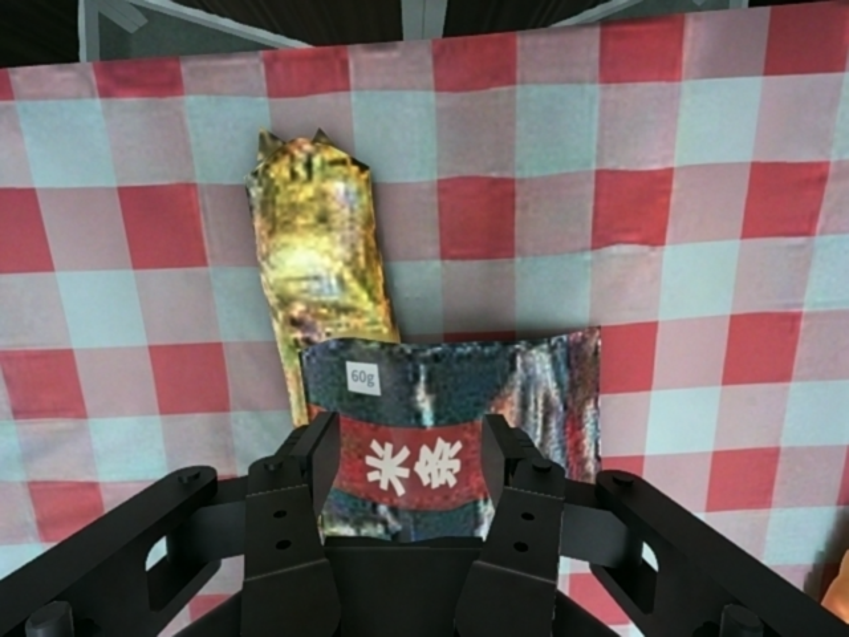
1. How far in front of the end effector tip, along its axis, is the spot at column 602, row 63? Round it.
7 centimeters.
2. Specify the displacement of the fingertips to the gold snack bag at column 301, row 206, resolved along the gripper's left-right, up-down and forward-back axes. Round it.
Left 5 centimeters / up 9 centimeters / forward 6 centimeters.
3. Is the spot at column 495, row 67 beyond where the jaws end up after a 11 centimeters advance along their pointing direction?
No.
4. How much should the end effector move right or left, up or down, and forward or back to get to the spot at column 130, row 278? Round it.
Left 15 centimeters / up 5 centimeters / forward 8 centimeters.
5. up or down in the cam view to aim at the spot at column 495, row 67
Up.
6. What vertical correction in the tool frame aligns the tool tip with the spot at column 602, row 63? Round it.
Up 16 centimeters.
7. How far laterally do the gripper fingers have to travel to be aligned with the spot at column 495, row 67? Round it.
Right 4 centimeters.
